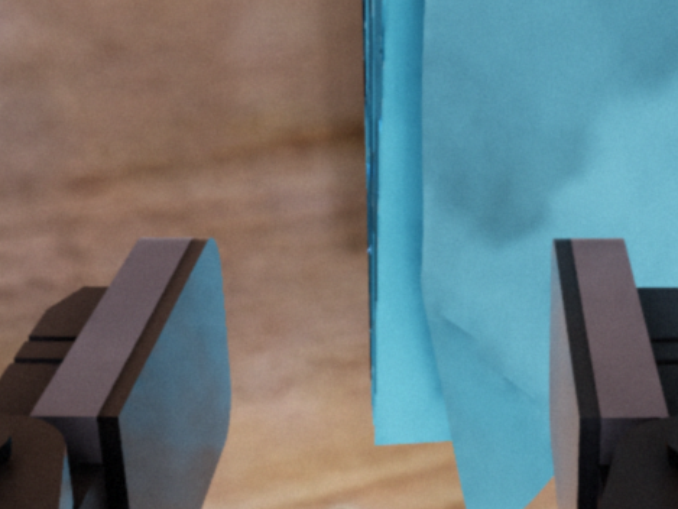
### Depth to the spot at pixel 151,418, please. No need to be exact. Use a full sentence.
The camera is separated from the spot at pixel 151,418 by 5 in.

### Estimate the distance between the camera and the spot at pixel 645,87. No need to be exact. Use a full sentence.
Looking through the camera, the spot at pixel 645,87 is about 7 in away.

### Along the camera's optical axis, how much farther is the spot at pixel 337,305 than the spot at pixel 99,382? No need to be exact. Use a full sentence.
How much farther the spot at pixel 337,305 is than the spot at pixel 99,382 from the camera: 5 in.

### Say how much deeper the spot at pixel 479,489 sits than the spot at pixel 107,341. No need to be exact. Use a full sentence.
Behind the spot at pixel 107,341, at a greater camera distance, sits the spot at pixel 479,489, by 2 in.

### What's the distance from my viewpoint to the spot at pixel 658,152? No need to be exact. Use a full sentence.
The spot at pixel 658,152 lies at roughly 7 in from the camera.

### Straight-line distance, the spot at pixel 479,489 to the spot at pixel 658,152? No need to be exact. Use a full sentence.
The spot at pixel 658,152 lies at a distance from the spot at pixel 479,489 of about 2 in.

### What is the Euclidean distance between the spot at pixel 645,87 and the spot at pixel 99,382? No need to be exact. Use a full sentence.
In the real scene, the spot at pixel 645,87 and the spot at pixel 99,382 are separated by 3 in, point to point.

